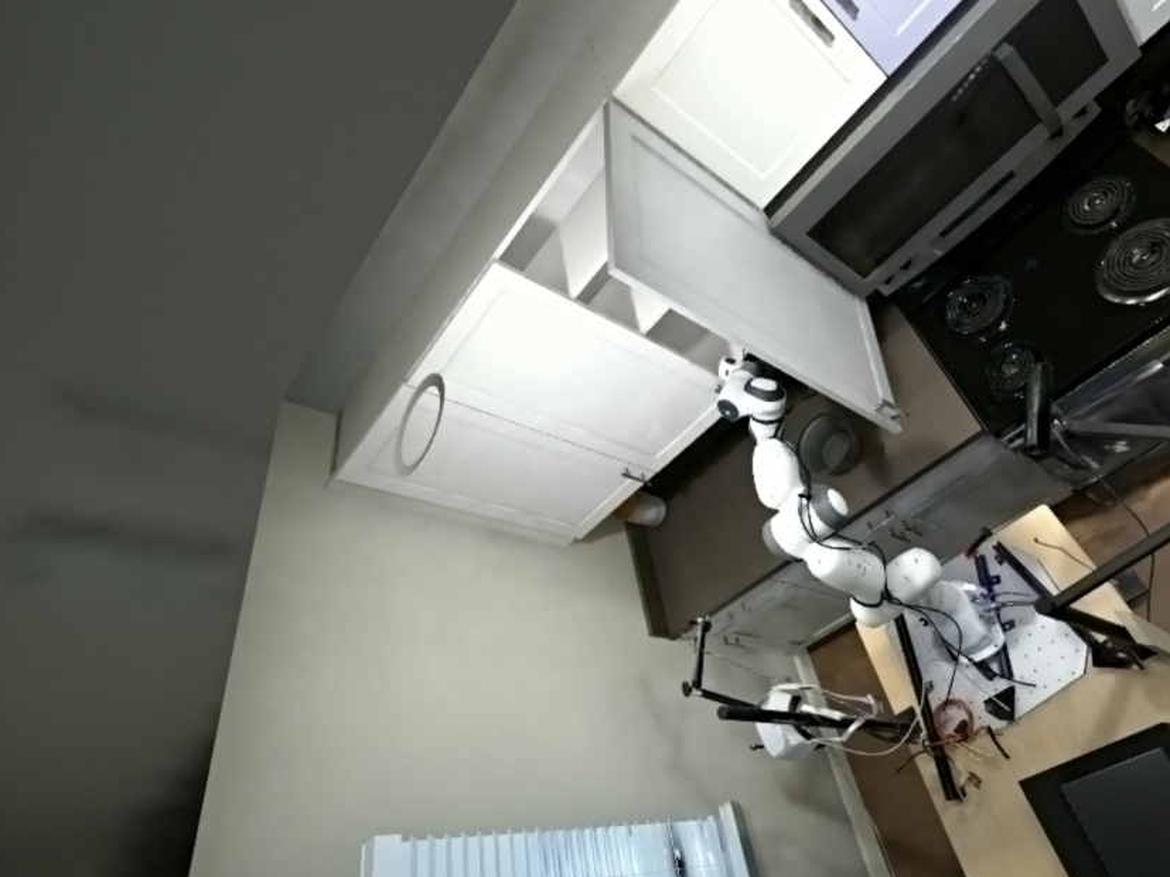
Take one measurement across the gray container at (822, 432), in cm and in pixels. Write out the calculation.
Physical span ≈ 21.3 cm
Edges: (809, 418), (844, 470)
Apparent span = √((844 − 809)² + (470 − 418)²) = 63 px
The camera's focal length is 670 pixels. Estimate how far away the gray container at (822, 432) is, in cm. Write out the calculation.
Depth = focal length × physical span / apparent span = 670 × 21.3 / 63 = 226.5 cm
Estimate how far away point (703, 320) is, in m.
1.248
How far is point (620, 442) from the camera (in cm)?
218.2
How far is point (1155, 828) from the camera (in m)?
1.392
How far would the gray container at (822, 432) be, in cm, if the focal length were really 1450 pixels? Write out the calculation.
Depth = focal length × physical span / apparent span = 1450 × 21.3 / 63 = 490.2 cm
